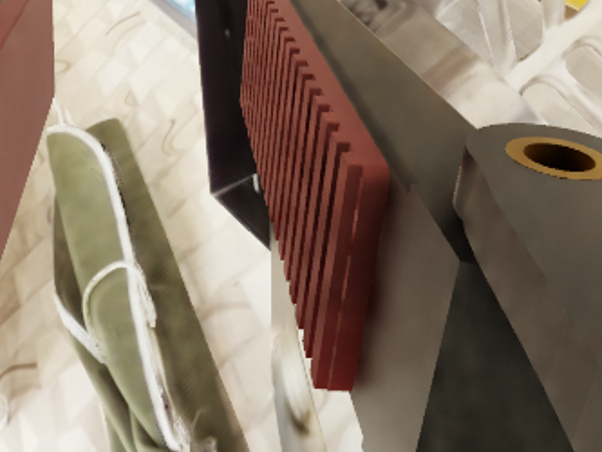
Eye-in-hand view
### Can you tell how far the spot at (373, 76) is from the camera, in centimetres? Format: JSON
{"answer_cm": 7.5}

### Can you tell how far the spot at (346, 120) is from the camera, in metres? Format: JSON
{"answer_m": 0.067}

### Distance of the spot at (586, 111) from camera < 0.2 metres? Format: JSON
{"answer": false}

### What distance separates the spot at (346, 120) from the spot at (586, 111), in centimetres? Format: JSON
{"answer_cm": 34.4}

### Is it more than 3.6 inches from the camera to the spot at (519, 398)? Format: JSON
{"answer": false}

